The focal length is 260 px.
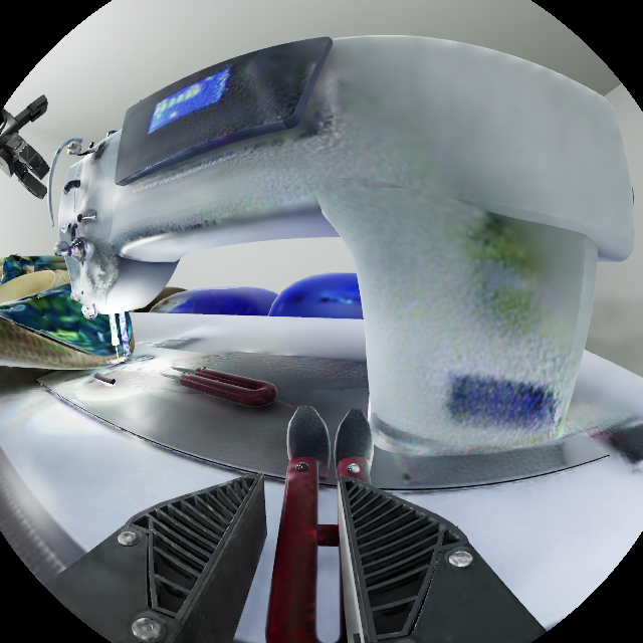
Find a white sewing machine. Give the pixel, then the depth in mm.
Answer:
(456, 226), 101 mm

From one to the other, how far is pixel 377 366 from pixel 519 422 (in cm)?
9.3

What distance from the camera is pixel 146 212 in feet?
0.46

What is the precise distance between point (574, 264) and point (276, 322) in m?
0.50

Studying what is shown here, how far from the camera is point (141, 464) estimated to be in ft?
0.35

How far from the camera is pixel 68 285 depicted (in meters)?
0.23

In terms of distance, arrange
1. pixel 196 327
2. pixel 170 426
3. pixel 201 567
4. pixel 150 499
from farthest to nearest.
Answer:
pixel 196 327 > pixel 170 426 > pixel 150 499 > pixel 201 567

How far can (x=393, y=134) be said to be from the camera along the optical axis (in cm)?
9.6

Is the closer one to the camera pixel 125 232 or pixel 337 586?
pixel 337 586

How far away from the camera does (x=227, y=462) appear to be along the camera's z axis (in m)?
0.12

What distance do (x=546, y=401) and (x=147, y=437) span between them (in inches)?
9.53

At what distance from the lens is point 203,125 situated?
0.351ft

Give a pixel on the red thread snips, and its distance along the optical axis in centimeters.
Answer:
[309, 434], 12.0 centimeters

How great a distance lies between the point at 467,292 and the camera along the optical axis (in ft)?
0.35

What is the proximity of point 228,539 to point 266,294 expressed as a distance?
0.94 m

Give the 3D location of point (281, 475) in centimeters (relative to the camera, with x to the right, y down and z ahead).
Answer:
(-2.0, 7.7, 11.5)

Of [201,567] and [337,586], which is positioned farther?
[337,586]

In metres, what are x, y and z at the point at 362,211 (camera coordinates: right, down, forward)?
(0.017, -0.047, 0.106)

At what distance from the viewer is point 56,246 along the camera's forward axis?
12.8cm
